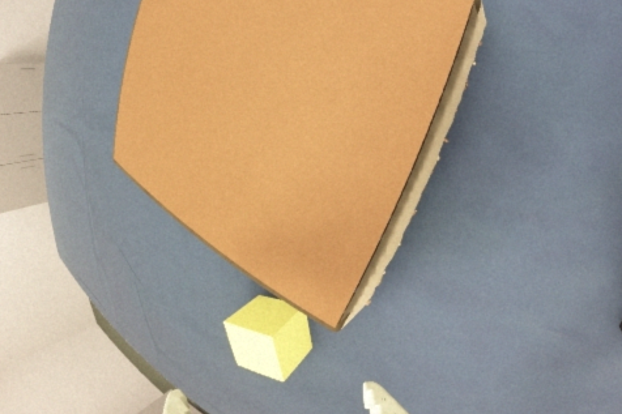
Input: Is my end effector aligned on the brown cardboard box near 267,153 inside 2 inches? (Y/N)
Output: N
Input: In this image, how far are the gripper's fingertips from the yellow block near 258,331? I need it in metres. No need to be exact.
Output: About 0.07 metres straight-line.
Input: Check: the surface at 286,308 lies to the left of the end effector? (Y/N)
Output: Y
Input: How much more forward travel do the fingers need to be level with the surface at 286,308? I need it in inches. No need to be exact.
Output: 3 inches forward.
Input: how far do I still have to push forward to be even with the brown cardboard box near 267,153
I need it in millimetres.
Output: Approx. 35 millimetres.
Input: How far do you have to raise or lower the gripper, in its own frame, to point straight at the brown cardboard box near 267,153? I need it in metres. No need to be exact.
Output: It's 0.10 metres up in the gripper's frame.
